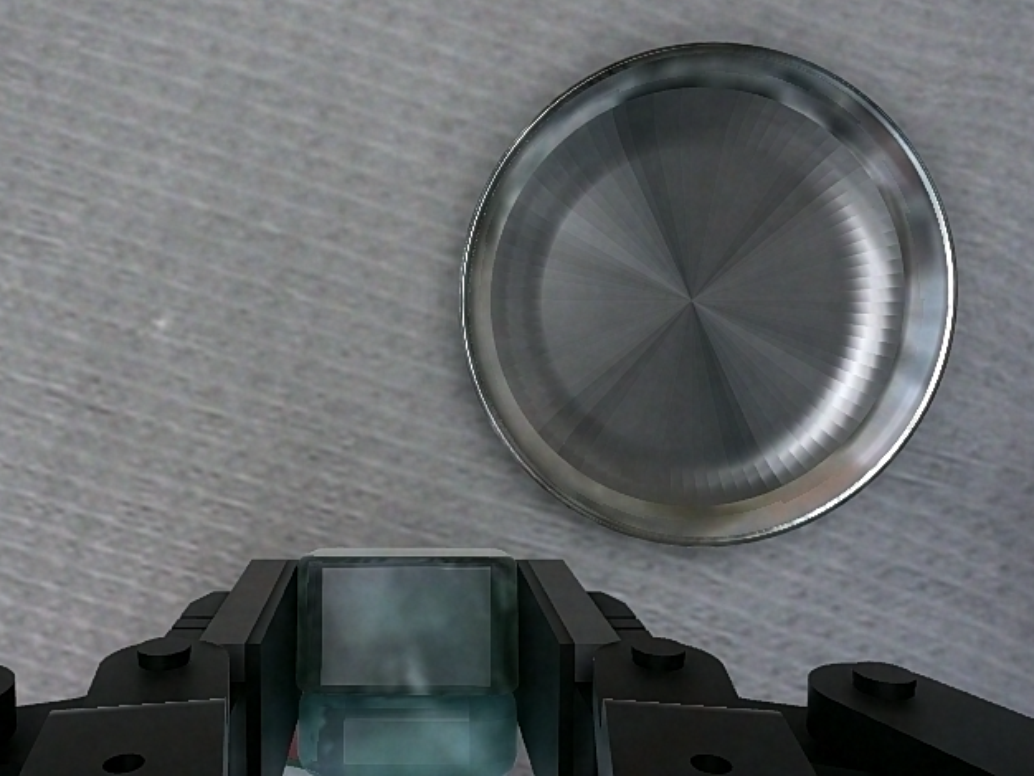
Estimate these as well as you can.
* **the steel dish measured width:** 13.7 centimetres
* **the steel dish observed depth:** 25.8 centimetres
